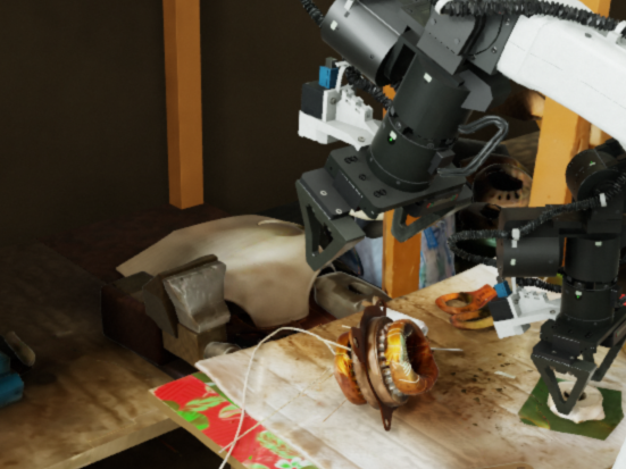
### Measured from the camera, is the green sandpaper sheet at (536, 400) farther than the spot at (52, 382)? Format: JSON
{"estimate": false}

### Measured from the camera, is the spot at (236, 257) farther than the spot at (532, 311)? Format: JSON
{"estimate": true}

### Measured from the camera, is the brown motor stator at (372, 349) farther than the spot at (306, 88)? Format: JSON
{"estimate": true}

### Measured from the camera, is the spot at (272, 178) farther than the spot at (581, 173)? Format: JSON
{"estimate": true}

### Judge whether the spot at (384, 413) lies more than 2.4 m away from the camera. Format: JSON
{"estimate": false}

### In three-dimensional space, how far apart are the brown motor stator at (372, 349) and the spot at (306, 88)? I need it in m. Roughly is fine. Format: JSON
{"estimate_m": 0.4}

